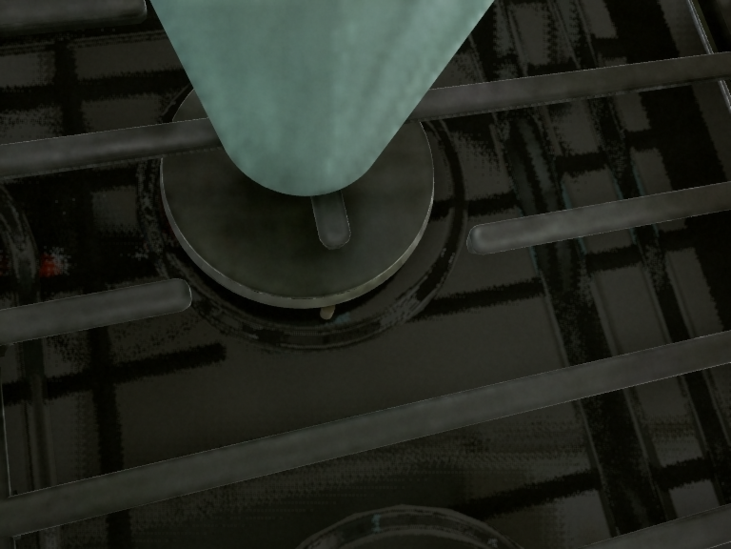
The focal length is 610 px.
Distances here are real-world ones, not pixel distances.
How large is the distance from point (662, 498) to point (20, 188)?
278 millimetres

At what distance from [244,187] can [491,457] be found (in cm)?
14.3

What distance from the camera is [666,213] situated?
0.684ft

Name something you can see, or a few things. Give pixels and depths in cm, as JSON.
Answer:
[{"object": "stove grate", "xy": [172, 475], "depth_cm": 16.5}]

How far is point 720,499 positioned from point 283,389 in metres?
0.17

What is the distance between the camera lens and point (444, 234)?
258mm

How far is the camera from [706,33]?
0.30 metres

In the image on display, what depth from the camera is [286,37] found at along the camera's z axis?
96mm

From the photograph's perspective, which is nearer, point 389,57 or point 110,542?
point 389,57

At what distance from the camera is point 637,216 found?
20.6 centimetres

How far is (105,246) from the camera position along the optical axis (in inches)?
9.53

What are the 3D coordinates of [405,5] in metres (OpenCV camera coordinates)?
(0.006, -0.039, 0.089)

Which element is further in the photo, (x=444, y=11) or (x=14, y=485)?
(x=14, y=485)

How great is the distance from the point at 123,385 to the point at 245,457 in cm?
8.4

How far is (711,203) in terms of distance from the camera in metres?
0.21

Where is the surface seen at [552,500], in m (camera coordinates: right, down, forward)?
(0.074, 0.089, 0.240)

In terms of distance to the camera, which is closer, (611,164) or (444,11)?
(444,11)

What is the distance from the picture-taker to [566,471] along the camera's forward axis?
0.24m
